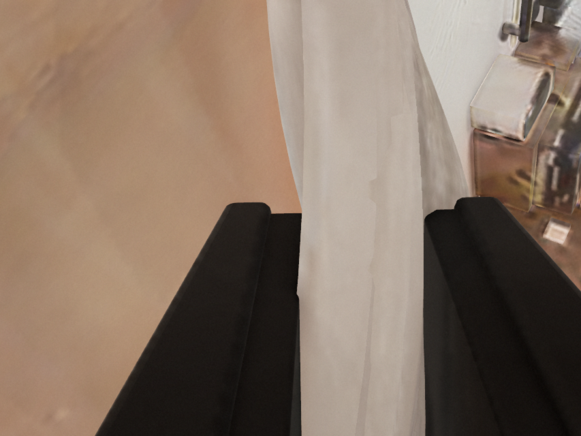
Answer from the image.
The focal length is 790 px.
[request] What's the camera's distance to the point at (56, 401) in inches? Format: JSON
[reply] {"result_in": 11.9}
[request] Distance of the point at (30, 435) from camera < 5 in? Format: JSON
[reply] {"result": false}
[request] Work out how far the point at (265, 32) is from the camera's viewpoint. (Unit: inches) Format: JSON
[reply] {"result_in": 13.4}
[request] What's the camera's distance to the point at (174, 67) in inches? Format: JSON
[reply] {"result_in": 11.6}
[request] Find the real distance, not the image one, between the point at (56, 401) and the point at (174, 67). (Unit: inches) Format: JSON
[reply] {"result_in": 5.2}
